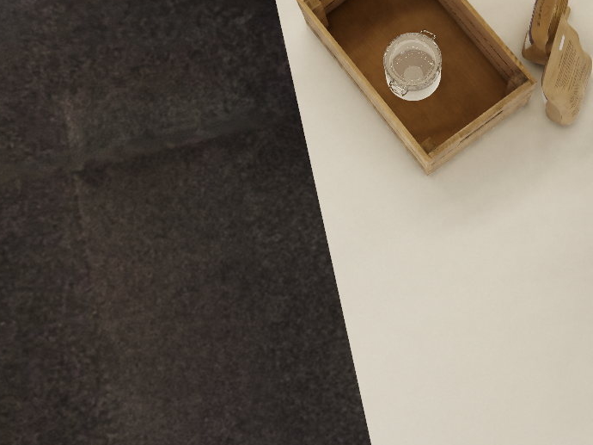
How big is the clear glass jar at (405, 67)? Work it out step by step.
Actual size: about 9.6 cm
Edges: (385, 72), (441, 60)
Apparent size = sqrt((441 - 385)^2 + (72 - 60)^2) = 57 px
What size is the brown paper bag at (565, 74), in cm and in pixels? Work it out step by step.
Actual size: about 15.8 cm
Edges: (552, 121), (578, 34)
Apparent size = sqrt((578 - 552)^2 + (121 - 34)^2) = 91 px
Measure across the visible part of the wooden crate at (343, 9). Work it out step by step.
Actual size: about 23.4 cm
Edges: (360, 91), (470, 4)
Apparent size = sqrt((470 - 360)^2 + (91 - 4)^2) = 140 px
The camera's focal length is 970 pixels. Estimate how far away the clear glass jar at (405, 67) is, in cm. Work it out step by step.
Distance = focal length * actual size / apparent size = 970 * 9.6 / 57 = 163.4 cm
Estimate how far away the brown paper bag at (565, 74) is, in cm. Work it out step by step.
Distance = focal length * actual size / apparent size = 970 * 15.8 / 91 = 168.4 cm
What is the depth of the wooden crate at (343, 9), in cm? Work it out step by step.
Distance = focal length * actual size / apparent size = 970 * 23.4 / 140 = 162.1 cm
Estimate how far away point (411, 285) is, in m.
1.648
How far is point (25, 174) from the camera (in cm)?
259.1
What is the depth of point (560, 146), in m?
1.657
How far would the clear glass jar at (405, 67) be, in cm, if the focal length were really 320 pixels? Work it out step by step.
Distance = focal length * actual size / apparent size = 320 * 9.6 / 57 = 53.9 cm
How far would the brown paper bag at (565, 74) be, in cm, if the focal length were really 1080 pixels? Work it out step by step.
Distance = focal length * actual size / apparent size = 1080 * 15.8 / 91 = 187.5 cm
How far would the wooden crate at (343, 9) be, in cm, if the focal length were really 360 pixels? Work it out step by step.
Distance = focal length * actual size / apparent size = 360 * 23.4 / 140 = 60.2 cm
